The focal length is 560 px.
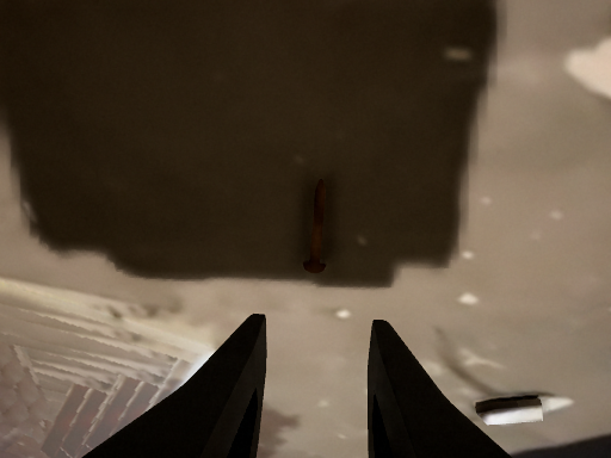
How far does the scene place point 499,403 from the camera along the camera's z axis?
0.549 feet

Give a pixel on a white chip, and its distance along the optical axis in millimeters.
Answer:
(497, 410), 166 millimeters

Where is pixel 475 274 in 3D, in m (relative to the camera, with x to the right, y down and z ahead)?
(0.044, 0.012, 0.145)

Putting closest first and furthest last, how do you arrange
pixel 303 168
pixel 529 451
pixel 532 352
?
pixel 303 168 → pixel 532 352 → pixel 529 451

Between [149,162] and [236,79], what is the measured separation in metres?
0.030

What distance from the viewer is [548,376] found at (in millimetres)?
163

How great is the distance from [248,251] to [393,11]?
0.067 metres

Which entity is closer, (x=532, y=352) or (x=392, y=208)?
(x=392, y=208)

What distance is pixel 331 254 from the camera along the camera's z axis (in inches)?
5.64

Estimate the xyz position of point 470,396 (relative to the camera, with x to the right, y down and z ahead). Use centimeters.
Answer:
(5.0, 5.1, 16.9)

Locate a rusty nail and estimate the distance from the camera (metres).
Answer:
(312, 261), 0.140 metres

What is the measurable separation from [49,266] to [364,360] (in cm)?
9.1

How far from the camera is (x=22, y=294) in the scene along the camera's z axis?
0.155 meters

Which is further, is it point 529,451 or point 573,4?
point 529,451

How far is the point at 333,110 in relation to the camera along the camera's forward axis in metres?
0.123

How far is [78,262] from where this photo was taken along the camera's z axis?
14.8 centimetres

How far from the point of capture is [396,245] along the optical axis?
141 millimetres

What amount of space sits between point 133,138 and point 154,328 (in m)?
0.058

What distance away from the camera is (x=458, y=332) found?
155 millimetres
